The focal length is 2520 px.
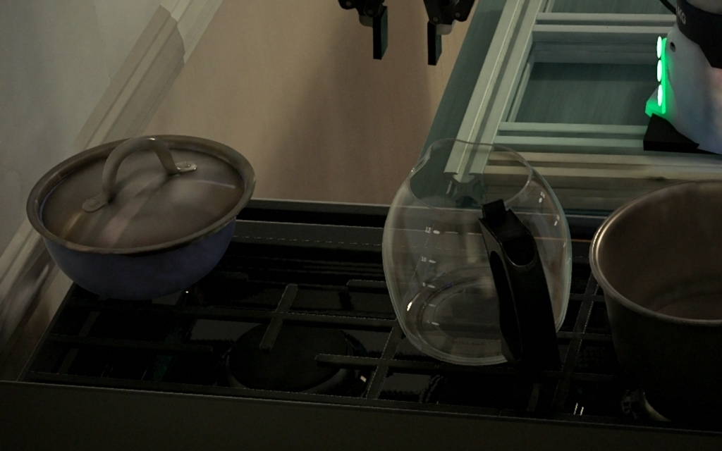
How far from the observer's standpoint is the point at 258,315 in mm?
2102

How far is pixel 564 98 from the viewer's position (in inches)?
98.33

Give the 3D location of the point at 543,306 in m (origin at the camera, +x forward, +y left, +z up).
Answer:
(1.913, -0.138, -0.062)

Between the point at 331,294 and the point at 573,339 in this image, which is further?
the point at 331,294

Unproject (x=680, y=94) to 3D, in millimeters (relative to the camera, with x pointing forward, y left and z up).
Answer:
(2323, -294, 121)

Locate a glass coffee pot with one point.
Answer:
(448, 246)

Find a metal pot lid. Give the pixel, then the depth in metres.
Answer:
[136, 199], 2.116 metres

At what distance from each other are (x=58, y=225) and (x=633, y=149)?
56.1 cm

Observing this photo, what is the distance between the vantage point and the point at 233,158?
7.148ft

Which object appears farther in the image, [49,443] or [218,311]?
[218,311]

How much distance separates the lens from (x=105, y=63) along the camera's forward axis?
244.2cm

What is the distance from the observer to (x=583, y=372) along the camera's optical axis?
2093 millimetres

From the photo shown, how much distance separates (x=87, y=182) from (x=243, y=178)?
134 mm

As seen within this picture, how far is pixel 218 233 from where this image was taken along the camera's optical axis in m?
2.103

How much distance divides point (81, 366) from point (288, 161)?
2.921 ft

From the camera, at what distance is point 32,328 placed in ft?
7.530

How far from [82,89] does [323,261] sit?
0.328 metres

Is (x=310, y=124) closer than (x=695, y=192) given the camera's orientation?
No

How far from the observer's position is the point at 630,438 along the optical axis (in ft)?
5.053
